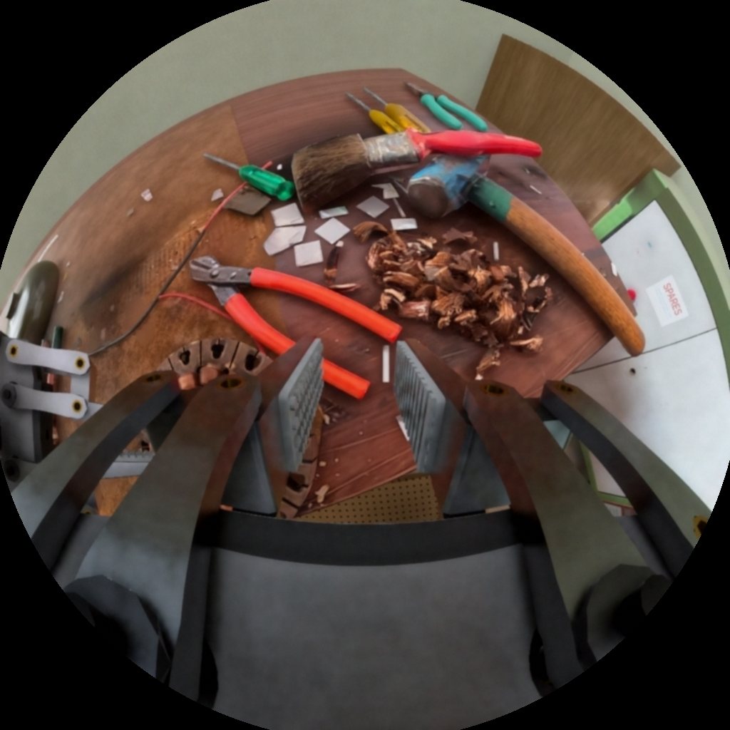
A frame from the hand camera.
Tell me how far into the scene the hammer at (448,186) sits, measured from the camera. [m] -> ~0.150 m
From the camera, how far is the red handled paint brush at (323,163) (m)? -> ~0.163 m
How far is the flat dark scrap at (248,201) from the red handled wire cutters at (235,303) (m)? -> ~0.107 m
I want to know how far the hammer at (448,186) is from the red handled paint brush at (323,163). [m] -> ~0.100 m
Compute the depth of the flat dark scrap at (248,201) in camera coordinates. [m] -> ~0.179 m
In this picture, how far from the camera is the spot at (401,508) (m)? -> ~0.402 m
The red handled wire cutters at (235,303) is how far from the camera (m)? -> ~0.151 m
